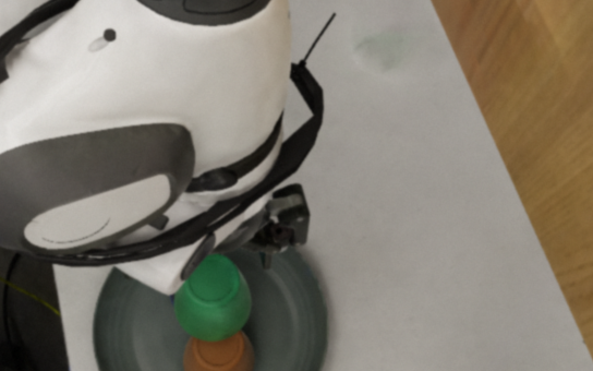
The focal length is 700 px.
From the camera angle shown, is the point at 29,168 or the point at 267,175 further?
the point at 267,175

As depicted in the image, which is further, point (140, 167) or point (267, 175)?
point (267, 175)

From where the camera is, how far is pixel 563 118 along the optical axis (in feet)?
0.88

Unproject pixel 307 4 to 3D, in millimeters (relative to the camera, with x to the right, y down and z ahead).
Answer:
(15, -247, 970)

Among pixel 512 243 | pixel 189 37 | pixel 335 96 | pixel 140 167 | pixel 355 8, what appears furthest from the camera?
pixel 355 8

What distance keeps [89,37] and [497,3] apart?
0.17m

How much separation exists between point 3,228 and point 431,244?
2.012 feet

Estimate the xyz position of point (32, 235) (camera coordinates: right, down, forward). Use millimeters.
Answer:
(-118, 22, 306)

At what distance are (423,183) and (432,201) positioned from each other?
0.03m

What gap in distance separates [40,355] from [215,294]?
3.668ft

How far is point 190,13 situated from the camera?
0.28 meters

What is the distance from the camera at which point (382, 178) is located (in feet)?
2.85

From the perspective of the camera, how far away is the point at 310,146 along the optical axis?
0.41 meters

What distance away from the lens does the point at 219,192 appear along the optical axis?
0.38 metres

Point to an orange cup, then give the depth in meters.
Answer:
(203, 369), 0.675 meters

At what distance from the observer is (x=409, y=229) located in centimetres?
84.3

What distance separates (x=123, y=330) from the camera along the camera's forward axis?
2.471ft

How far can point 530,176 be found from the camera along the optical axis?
299mm
